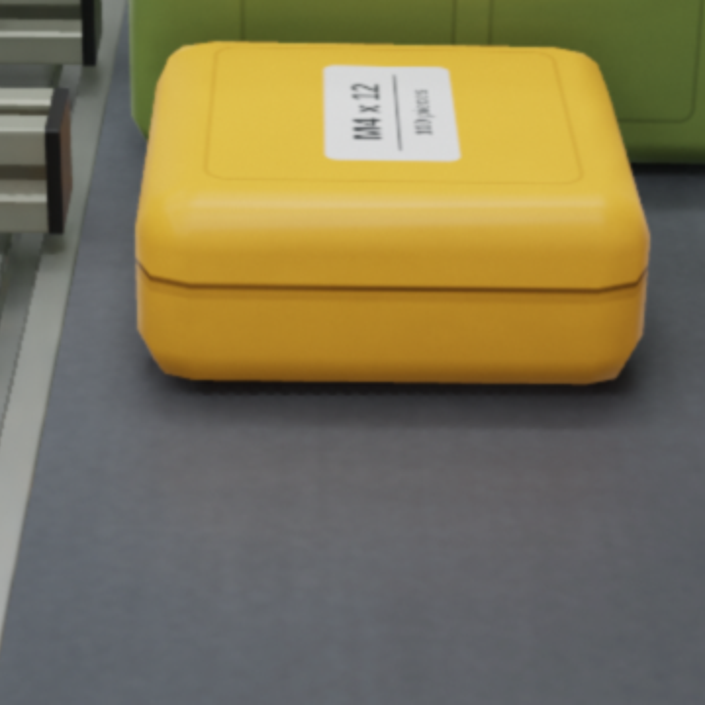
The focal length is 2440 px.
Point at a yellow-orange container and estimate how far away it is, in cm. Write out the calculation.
Position in the image: (490, 251)
Endpoints: (139, 209), (643, 218)
Size in the image = √((643 − 139)² + (218 − 209)²) = 504 px
Actual size ≈ 11.6 cm
Depth = focal length × actual size / size in the image = 2440 × 11.6 / 504 = 56.2 cm
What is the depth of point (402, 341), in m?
0.57
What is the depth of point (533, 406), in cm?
57.5
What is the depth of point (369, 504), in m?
0.53
